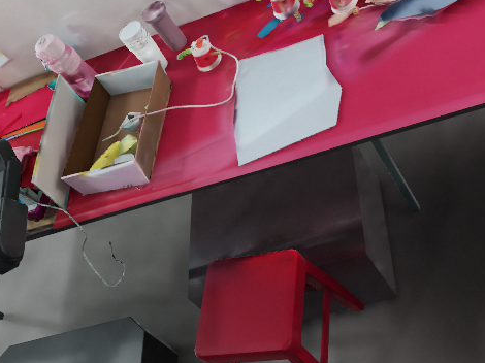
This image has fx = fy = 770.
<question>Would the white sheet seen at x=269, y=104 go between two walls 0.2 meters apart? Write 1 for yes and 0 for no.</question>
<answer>0</answer>
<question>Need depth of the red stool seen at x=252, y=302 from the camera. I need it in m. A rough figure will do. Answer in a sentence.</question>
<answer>The distance between the camera and the red stool seen at x=252, y=302 comes out to 2.1 meters.</answer>
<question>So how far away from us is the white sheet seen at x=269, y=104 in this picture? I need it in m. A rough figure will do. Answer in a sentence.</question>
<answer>The white sheet seen at x=269, y=104 has a depth from the camera of 2.0 meters.</answer>
